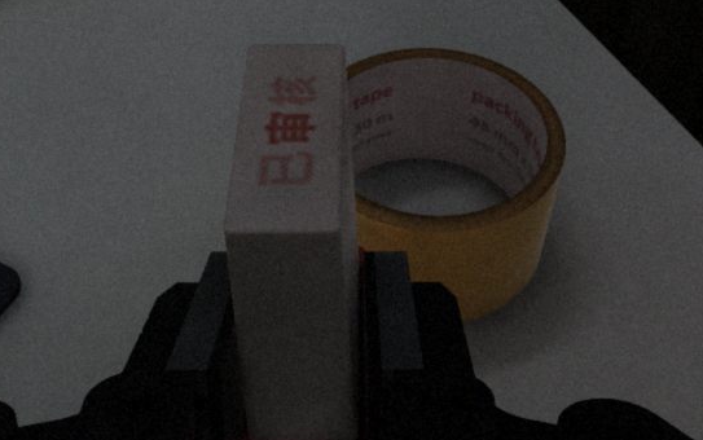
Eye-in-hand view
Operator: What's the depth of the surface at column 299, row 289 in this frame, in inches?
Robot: 4.0
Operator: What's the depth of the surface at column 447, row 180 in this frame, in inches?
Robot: 13.8
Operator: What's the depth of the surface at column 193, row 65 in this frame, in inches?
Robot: 15.6
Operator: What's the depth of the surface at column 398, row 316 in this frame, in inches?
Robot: 4.8
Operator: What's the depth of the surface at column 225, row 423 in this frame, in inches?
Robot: 4.5
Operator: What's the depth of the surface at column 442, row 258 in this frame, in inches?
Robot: 10.9
